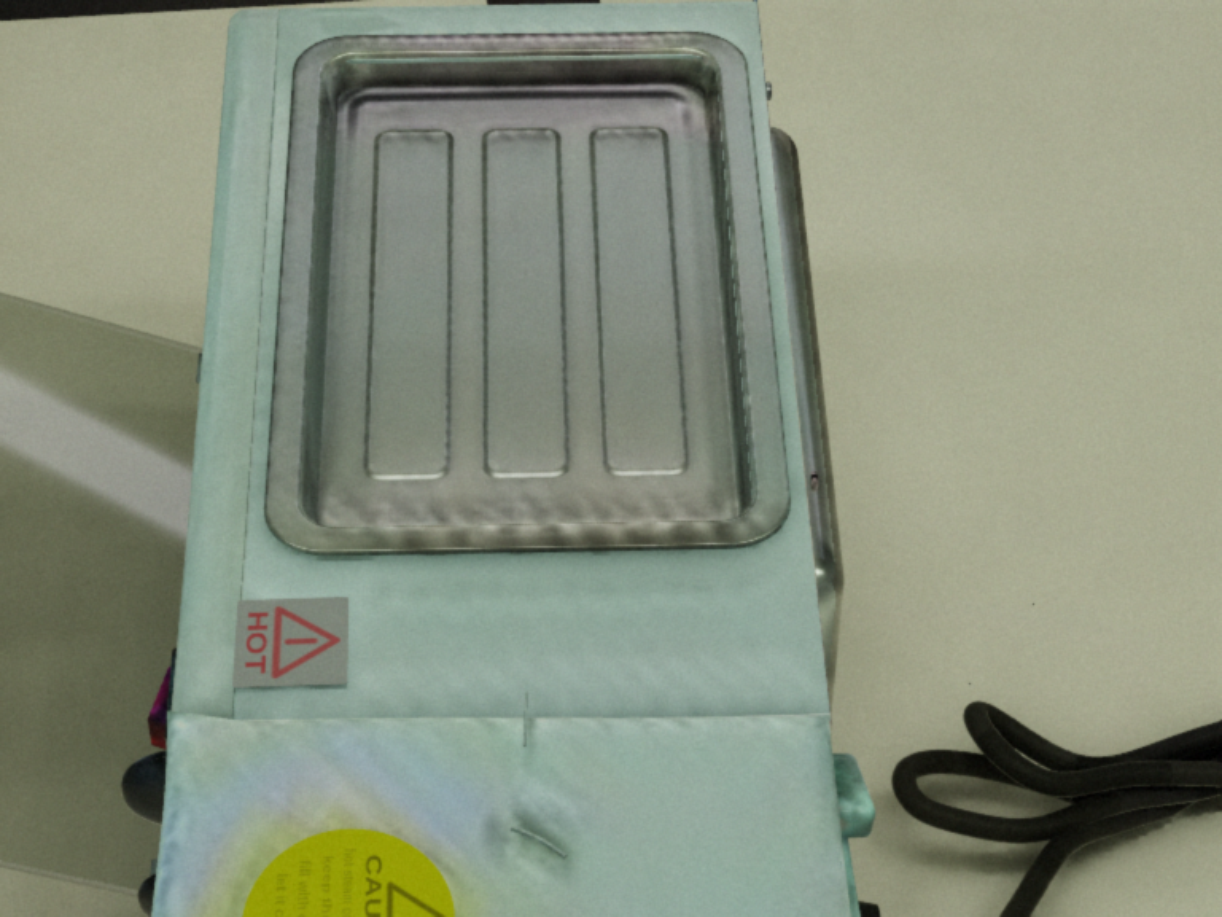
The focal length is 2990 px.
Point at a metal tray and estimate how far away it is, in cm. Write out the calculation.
Pixel: (509, 339)
Edges: (278, 296), (769, 289)
Size in the image = sqrt((769 - 278)**2 + (296 - 289)**2) = 491 px
Physical size ~ 15.0 cm
Depth = focal length * physical size / size in the image = 2990 * 15.0 / 491 = 91.3 cm
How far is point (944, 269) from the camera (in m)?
1.227
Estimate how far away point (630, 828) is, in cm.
76.9
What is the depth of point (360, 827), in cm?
76.7
